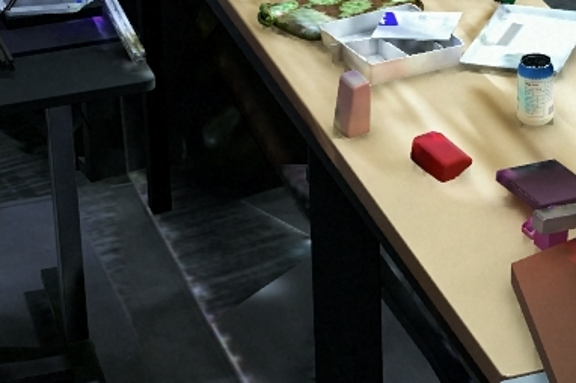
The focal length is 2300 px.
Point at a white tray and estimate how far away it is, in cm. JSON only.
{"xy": [563, 29], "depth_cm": 455.0}
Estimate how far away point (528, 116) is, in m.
4.15
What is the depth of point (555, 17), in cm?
459.8
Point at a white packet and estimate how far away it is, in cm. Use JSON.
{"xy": [416, 23], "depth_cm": 446.0}
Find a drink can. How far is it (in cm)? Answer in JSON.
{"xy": [539, 71], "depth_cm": 411.9}
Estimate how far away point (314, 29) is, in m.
4.48
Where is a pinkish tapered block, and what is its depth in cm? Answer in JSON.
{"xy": [346, 113], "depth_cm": 410.3}
